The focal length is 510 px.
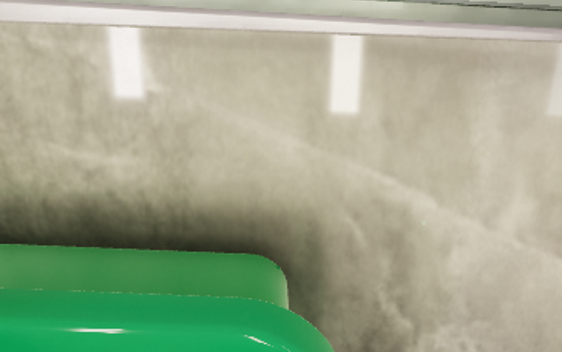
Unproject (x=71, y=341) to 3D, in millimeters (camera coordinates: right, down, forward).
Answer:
(-36, 29, 88)

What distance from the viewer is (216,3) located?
179 millimetres

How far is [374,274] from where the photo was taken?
0.15 m

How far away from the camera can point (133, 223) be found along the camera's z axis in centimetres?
14.9

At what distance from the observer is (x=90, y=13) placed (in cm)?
14.5

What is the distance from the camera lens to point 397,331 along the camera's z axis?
0.502ft

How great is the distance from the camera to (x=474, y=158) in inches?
5.33

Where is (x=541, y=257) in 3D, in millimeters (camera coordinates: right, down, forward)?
(76, 24, 142)

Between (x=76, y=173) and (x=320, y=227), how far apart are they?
0.07 meters

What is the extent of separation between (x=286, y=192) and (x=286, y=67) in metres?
0.03

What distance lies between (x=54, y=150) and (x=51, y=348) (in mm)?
70

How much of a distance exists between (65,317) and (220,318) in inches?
1.06

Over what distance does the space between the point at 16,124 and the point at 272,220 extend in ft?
0.24

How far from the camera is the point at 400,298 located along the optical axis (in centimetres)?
15.0

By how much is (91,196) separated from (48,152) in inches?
0.65

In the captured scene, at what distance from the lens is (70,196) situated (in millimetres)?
148

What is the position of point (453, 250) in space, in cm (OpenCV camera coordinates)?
(5.0, 2.2, 14.4)

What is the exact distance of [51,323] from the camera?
0.09 meters
